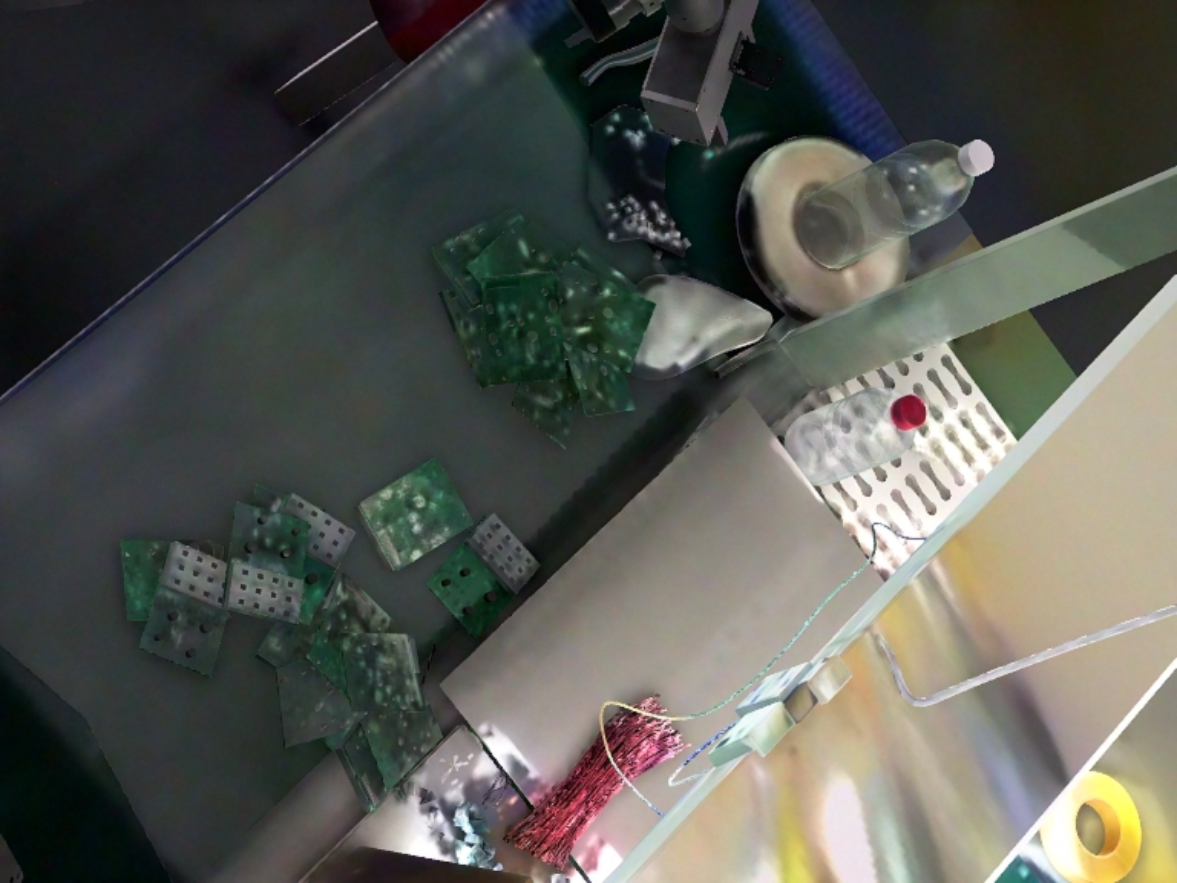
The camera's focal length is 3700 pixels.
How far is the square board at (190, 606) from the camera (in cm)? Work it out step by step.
Real span ~ 7.9 cm
Edge pixels: (173, 662), (206, 555)
Span in the image = sqrt((206 - 173)**2 + (662 - 555)**2) = 112 px
Distance = focal length * real span / span in the image = 3700 * 7.9 / 112 = 261.0 cm
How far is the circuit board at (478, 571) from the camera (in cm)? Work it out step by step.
Real span ~ 5.6 cm
Edge pixels: (454, 550), (510, 599)
Span in the image = sqrt((510 - 454)**2 + (599 - 550)**2) = 74 px
Distance = focal length * real span / span in the image = 3700 * 5.6 / 74 = 280.0 cm
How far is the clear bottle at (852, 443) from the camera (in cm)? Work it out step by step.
Real span ~ 5.7 cm
Edge pixels: (835, 401), (864, 471)
Span in the image = sqrt((864 - 835)**2 + (471 - 401)**2) = 76 px
Distance = focal length * real span / span in the image = 3700 * 5.7 / 76 = 277.5 cm
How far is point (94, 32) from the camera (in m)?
3.50
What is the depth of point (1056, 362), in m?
3.06
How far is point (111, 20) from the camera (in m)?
3.52
